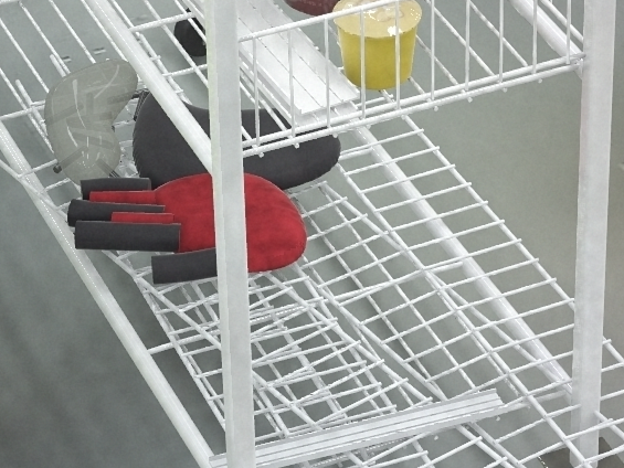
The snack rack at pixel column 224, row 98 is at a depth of 1.88 m.
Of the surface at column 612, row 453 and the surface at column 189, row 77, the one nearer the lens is the surface at column 612, row 453.
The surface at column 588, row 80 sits 1.99 m from the camera.
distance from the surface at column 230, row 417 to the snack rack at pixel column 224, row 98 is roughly 0.24 m
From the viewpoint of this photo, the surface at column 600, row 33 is 1.97 m away.
